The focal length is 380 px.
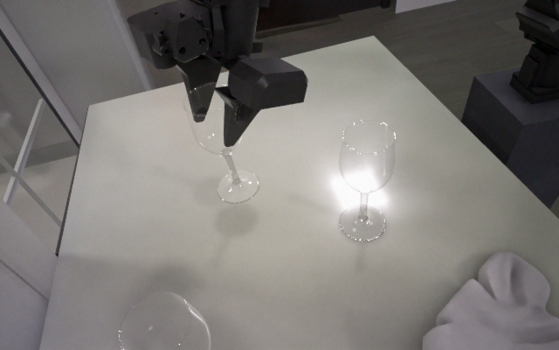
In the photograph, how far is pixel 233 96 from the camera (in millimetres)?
316

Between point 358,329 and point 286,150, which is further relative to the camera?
point 286,150

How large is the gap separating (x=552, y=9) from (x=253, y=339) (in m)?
0.531

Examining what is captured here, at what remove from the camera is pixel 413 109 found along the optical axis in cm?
60.4

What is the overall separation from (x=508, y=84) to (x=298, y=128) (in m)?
0.358

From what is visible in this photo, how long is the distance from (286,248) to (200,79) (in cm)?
21.6

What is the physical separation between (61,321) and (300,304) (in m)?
0.265

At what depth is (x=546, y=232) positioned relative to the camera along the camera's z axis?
1.401 feet

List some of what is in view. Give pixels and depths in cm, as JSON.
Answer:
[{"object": "clear wine glass", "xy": [238, 187], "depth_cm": 47.6}]

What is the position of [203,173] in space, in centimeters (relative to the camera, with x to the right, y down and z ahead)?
(-11.1, -0.2, 55.6)

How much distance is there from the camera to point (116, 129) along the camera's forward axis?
656mm

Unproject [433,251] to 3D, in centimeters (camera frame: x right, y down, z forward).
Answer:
(17.4, 8.6, 42.6)

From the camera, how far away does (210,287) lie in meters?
0.426

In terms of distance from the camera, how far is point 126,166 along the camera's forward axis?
0.586 m

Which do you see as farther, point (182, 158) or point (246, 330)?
point (182, 158)

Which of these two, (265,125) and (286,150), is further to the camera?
(265,125)

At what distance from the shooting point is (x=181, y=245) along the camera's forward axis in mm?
471

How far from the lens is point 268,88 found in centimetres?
29.8
